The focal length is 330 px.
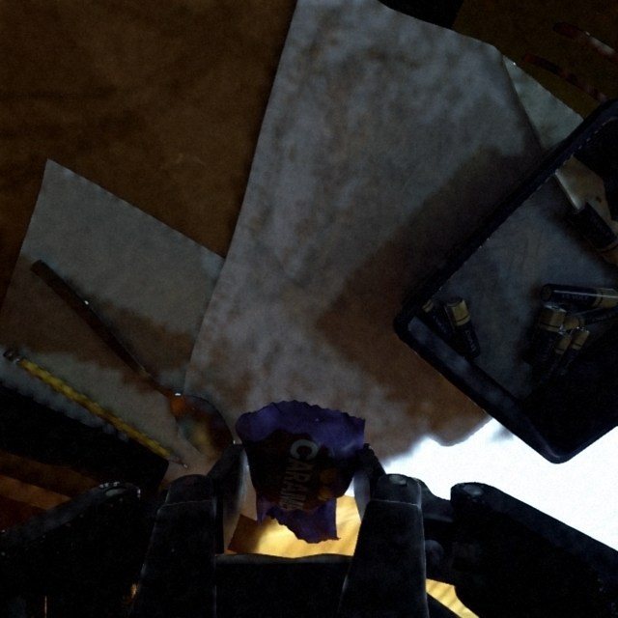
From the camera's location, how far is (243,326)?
0.872 feet

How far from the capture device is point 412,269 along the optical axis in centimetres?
25.1

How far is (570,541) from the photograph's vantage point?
0.215 ft

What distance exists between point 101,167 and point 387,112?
0.655 ft

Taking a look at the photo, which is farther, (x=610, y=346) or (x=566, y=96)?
(x=566, y=96)

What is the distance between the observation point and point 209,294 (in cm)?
26.0

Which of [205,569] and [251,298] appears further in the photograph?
[251,298]

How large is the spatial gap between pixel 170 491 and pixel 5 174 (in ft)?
0.894

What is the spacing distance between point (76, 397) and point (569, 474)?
0.444 m

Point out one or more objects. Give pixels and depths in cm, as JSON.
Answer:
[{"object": "spoon", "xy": [213, 432], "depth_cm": 28.7}, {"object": "purple packet", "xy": [283, 469], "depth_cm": 12.3}, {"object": "thin yellow stick", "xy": [119, 425], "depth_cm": 28.9}, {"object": "batteries", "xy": [584, 297], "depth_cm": 23.8}, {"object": "battery", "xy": [568, 323], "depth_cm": 24.9}]

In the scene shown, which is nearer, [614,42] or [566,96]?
[614,42]

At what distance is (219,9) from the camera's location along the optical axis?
0.675 feet

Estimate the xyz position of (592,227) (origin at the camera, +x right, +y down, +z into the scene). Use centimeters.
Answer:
(19.0, -5.5, 22.4)

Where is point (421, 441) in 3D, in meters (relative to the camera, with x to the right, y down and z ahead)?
(0.101, 0.119, 0.298)

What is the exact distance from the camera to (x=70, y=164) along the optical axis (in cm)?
23.4

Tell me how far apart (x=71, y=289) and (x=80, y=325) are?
0.031 m

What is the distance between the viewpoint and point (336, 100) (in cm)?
21.5

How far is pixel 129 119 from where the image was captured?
0.225 m
